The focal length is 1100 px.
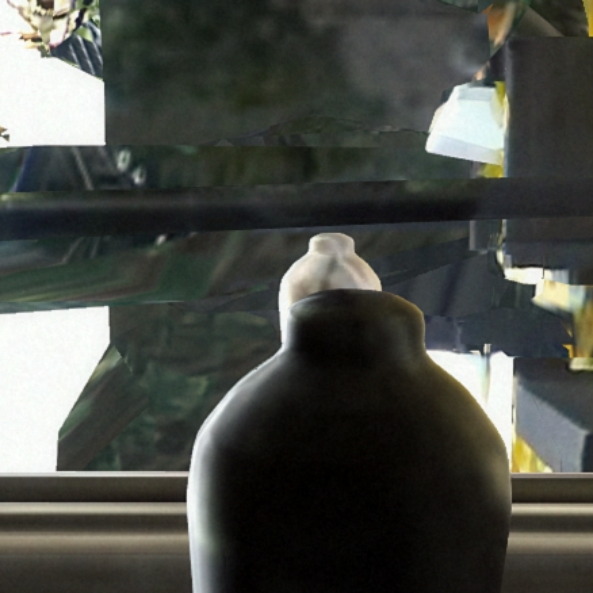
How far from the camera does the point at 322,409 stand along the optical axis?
6.5 cm

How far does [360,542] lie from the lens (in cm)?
6.2

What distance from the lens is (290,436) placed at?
0.211 feet

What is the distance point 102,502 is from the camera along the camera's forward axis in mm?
142

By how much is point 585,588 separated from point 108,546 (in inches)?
2.33

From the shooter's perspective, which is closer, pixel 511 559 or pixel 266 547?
pixel 266 547

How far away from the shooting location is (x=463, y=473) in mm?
65

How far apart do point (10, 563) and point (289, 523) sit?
8.3cm

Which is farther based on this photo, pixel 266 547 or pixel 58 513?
pixel 58 513

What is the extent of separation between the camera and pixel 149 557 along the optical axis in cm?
13.5

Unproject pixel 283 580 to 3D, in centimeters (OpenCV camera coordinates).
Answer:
(-0.1, 1.7, 6.3)

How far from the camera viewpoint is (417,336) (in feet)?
0.23

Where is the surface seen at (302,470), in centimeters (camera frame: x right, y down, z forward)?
(0.0, 1.0, 6.3)

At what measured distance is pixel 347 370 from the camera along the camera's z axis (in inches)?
2.63

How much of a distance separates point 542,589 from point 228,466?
0.08 m

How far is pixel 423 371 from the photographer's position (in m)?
0.07

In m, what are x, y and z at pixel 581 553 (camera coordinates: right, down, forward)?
(0.035, 0.032, 0.134)

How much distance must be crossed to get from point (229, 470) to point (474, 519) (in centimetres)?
1.5
